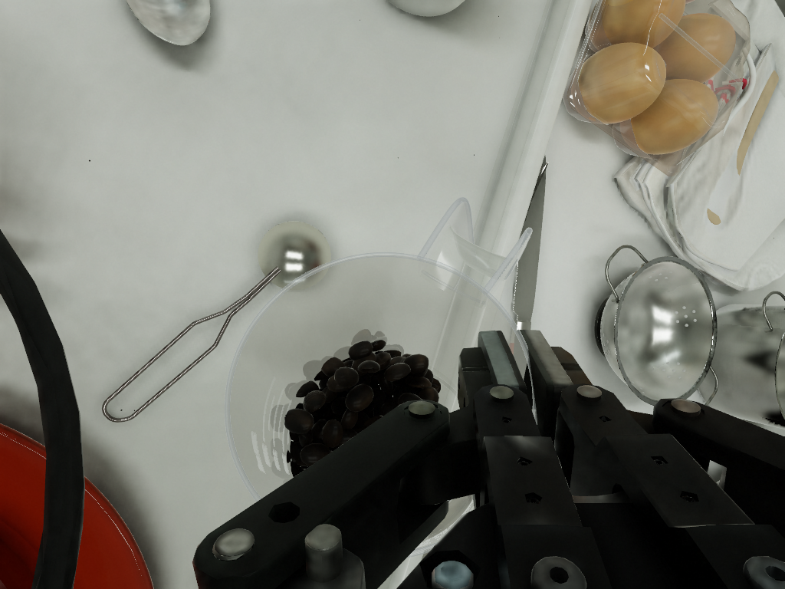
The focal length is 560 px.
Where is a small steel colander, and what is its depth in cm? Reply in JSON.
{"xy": [674, 343], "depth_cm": 40.3}
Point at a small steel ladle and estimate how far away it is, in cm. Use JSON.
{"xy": [298, 251], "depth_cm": 29.9}
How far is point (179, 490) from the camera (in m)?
0.28
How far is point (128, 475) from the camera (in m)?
0.27
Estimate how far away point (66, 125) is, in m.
0.26
